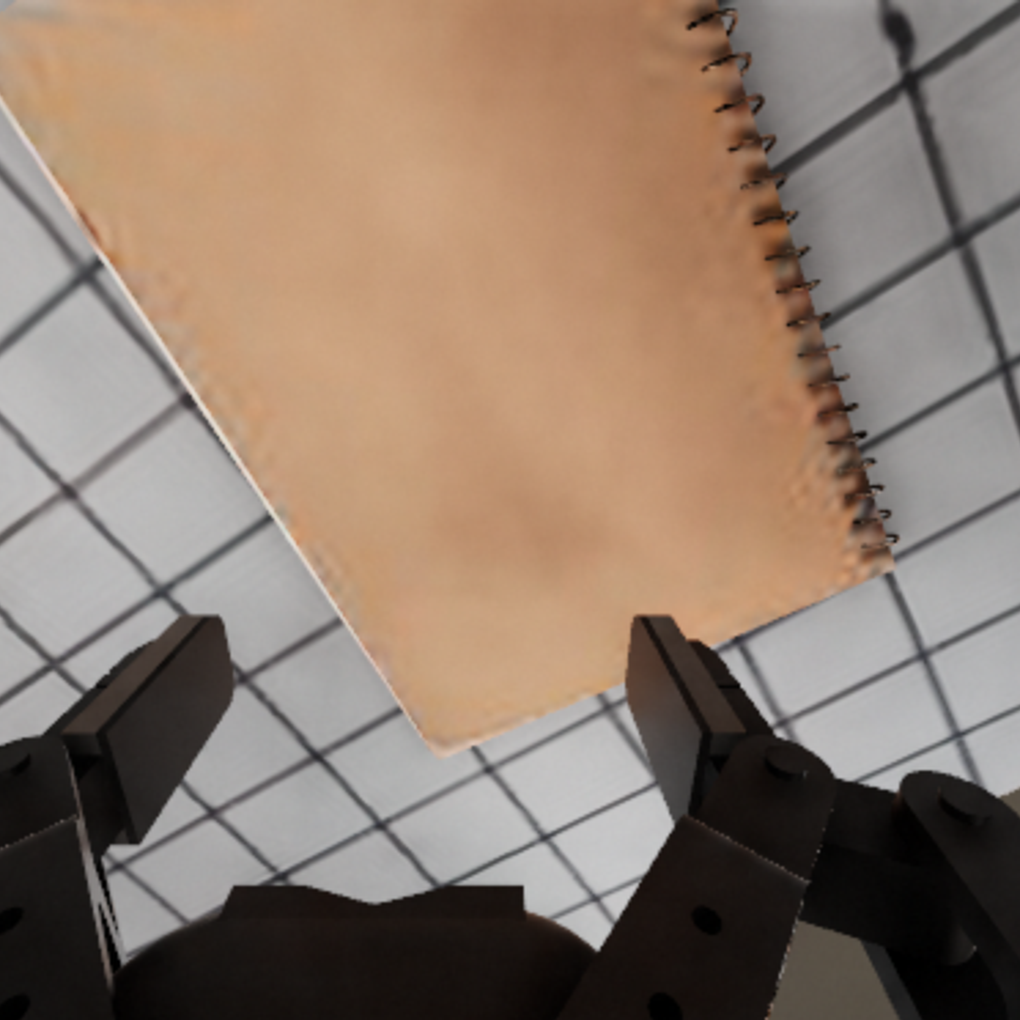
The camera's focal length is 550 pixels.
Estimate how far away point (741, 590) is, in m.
0.161
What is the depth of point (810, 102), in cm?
13.2
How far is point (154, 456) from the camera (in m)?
0.160
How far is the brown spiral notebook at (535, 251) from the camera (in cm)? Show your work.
True size: about 14.8 cm
Endpoints: (192, 395), (764, 156)
Size in the image = sqrt((764 - 192)^2 + (395 - 156)^2) = 620 px
Distance from the camera = focal length * true size / size in the image = 550 * 14.8 / 620 = 13.1 cm
